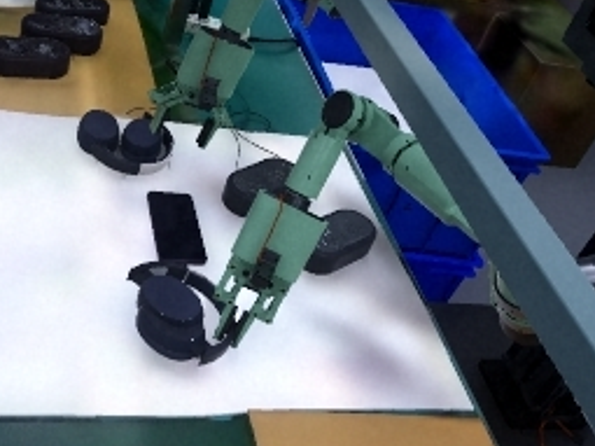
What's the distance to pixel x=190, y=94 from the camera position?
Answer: 1.27 meters.
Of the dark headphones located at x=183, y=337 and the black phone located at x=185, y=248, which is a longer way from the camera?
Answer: The black phone.
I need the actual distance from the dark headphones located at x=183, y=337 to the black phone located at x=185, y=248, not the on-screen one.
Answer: 0.25 meters.
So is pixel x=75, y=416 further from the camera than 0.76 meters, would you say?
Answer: Yes.
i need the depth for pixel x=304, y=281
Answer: 1.30 meters.
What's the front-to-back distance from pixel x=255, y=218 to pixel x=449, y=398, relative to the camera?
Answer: 0.17 meters.
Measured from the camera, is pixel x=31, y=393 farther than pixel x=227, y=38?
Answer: No.
